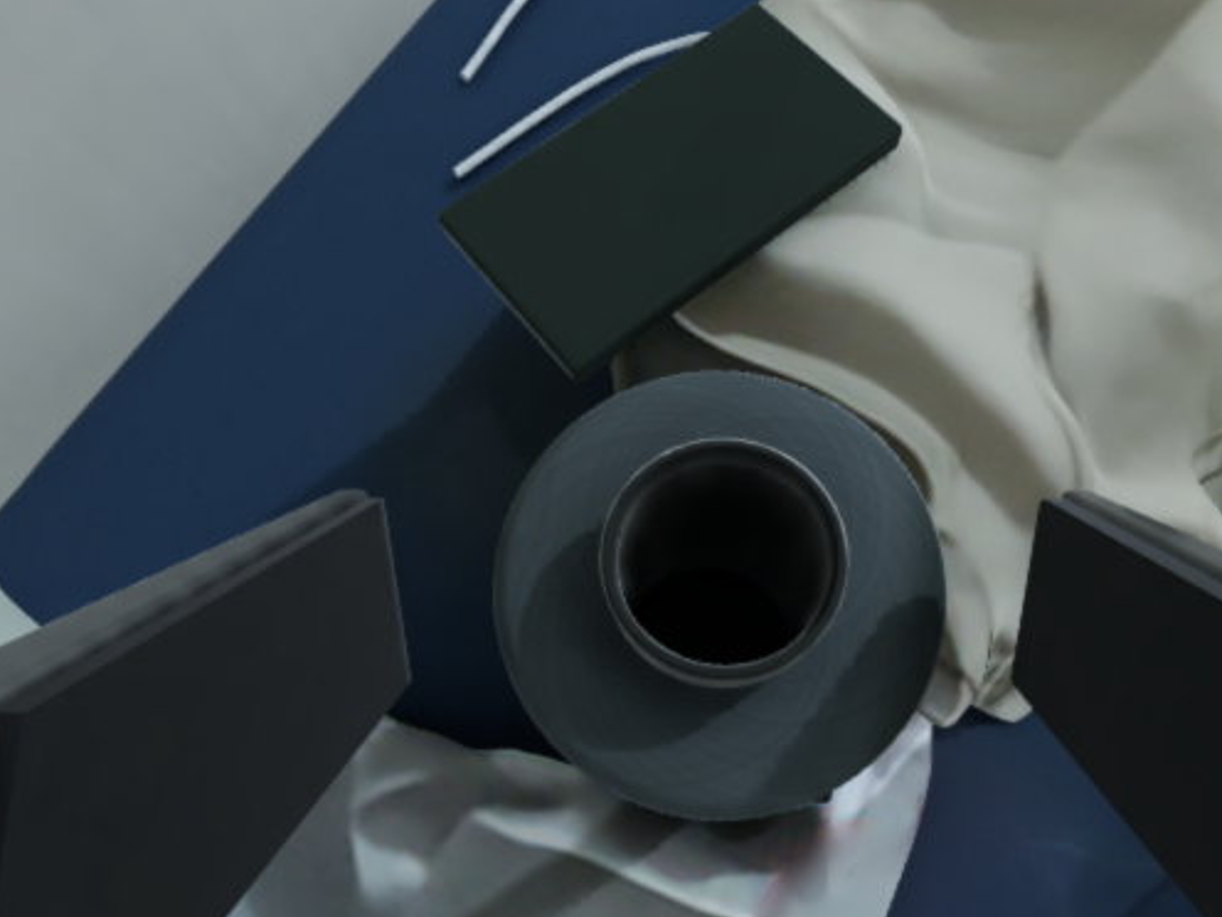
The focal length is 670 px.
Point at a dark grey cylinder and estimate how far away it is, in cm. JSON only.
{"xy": [636, 489], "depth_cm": 9.3}
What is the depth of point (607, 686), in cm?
9.8
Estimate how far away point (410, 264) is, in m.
0.29
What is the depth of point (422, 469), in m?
0.27
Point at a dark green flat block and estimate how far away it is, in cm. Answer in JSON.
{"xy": [570, 208], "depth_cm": 17.8}
